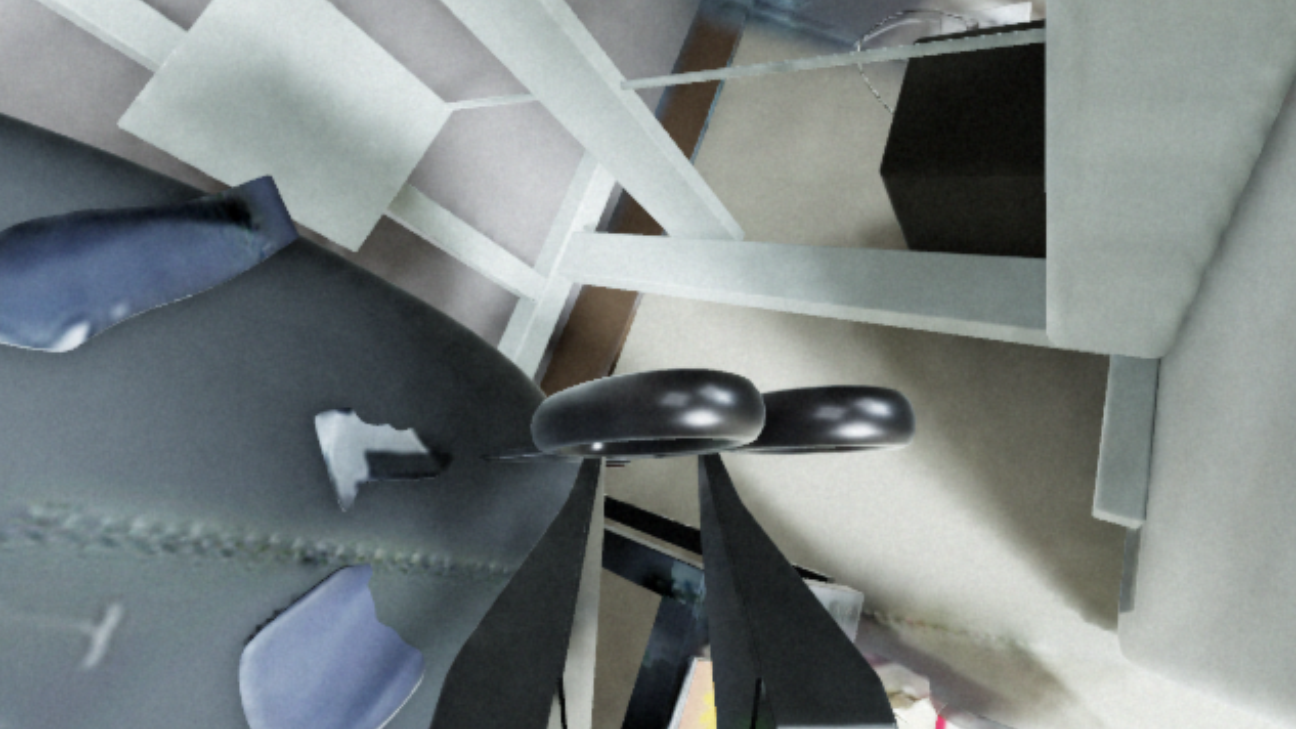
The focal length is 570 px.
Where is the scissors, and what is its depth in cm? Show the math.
Position in the image: (822, 422)
Edge pixels: (530, 425), (909, 401)
Size in the image = √((909 - 530)² + (425 - 401)²) = 380 px
Real size ≈ 5.9 cm
Depth = focal length × real size / size in the image = 570 × 5.9 / 380 = 8.8 cm
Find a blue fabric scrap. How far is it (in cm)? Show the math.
Position in the image: (80, 275)
Edge pixels: (95, 209), (140, 313)
Size in the image = √((140 - 95)² + (313 - 209)²) = 113 px
Real size ≈ 3.0 cm
Depth = focal length × real size / size in the image = 570 × 3.0 / 113 = 15.1 cm
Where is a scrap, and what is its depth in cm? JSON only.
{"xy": [381, 459], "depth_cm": 22.8}
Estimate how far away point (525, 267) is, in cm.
85.0
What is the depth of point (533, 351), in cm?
87.3
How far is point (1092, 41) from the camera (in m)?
0.207
